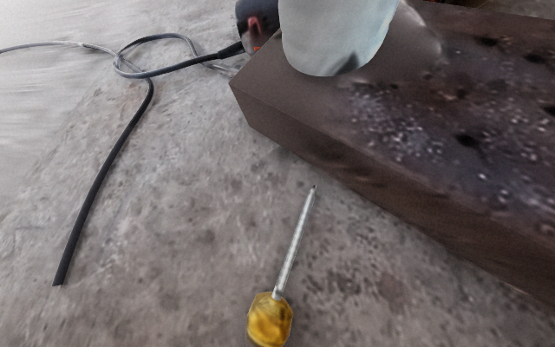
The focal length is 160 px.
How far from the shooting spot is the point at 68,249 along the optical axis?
0.517ft

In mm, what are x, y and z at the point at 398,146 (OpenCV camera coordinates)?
(68, -15, 90)

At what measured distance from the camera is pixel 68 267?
6.12 inches

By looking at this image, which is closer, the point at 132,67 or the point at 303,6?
the point at 303,6

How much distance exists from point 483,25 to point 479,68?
0.140ft

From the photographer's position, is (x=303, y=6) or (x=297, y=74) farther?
(x=297, y=74)

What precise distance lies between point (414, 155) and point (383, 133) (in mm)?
20

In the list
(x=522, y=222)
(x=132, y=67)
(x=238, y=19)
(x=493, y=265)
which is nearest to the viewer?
(x=522, y=222)

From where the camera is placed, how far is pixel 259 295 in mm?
108

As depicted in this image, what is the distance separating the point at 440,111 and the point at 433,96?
0.011m

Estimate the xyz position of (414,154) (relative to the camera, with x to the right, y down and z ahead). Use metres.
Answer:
(0.074, -0.010, 0.087)

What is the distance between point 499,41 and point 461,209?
0.120 m

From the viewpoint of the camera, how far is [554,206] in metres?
0.069

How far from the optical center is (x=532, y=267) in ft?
0.255

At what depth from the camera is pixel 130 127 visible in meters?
0.209

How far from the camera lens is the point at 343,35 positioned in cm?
8.7

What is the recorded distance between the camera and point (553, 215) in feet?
0.223
